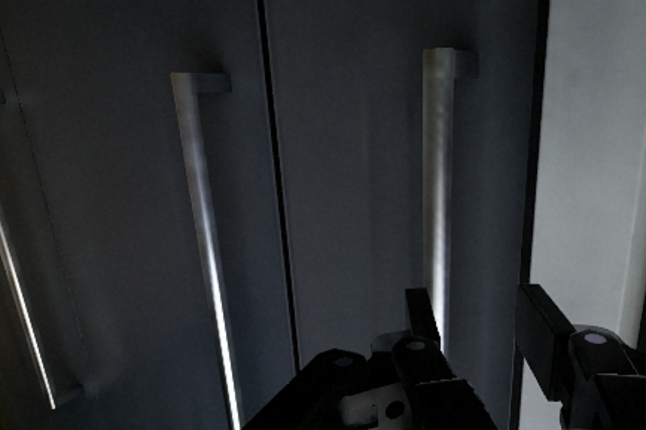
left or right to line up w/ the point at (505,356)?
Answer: right
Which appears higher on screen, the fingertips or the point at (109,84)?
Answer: the point at (109,84)
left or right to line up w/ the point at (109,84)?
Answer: left
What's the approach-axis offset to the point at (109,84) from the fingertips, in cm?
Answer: approx. 24.0 centimetres
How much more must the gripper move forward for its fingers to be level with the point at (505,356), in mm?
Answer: approx. 76 millimetres
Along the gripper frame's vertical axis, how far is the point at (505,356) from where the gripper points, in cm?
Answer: down: 6.3 centimetres
